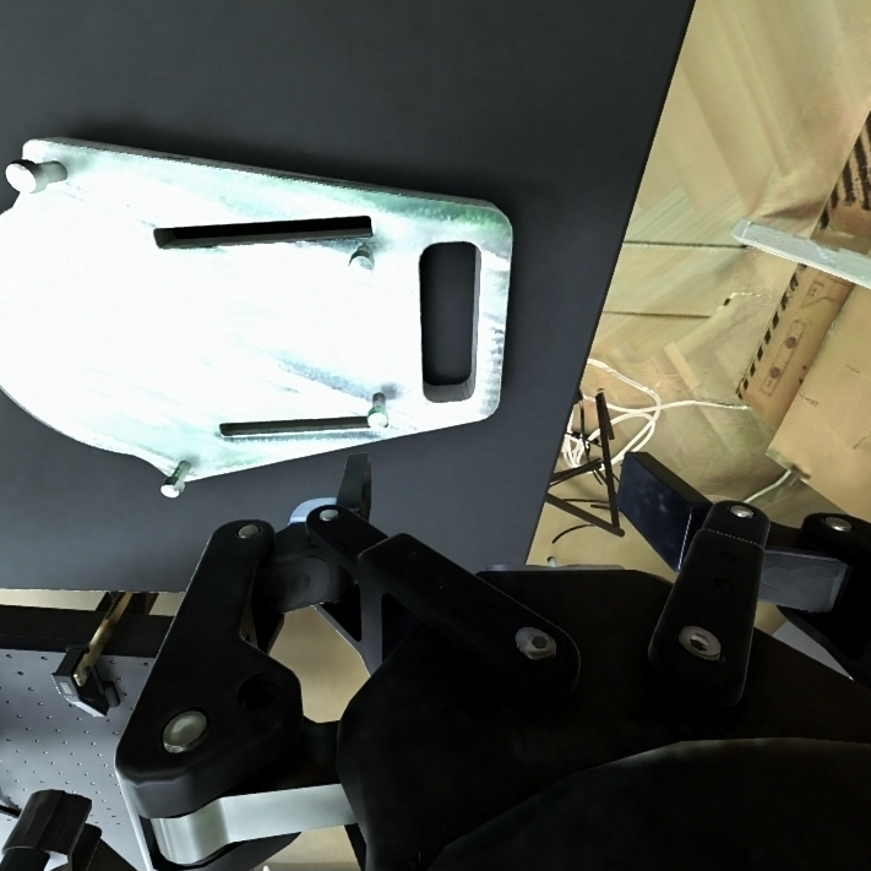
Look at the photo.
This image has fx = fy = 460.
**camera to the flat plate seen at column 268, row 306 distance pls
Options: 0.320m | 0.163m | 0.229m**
0.229m

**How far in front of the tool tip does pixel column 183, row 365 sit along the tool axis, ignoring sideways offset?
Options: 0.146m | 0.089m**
0.089m

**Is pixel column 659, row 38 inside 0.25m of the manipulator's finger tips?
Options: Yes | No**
Yes

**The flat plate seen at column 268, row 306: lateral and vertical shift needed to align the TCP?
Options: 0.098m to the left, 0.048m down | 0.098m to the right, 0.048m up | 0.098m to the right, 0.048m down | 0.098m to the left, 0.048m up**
0.098m to the left, 0.048m up

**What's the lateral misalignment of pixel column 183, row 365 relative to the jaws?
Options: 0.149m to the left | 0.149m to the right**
0.149m to the left

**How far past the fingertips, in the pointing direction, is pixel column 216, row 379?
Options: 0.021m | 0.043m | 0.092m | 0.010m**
0.092m

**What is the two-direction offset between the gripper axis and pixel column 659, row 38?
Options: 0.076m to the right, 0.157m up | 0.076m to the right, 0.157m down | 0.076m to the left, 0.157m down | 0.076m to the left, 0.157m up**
0.076m to the right, 0.157m up

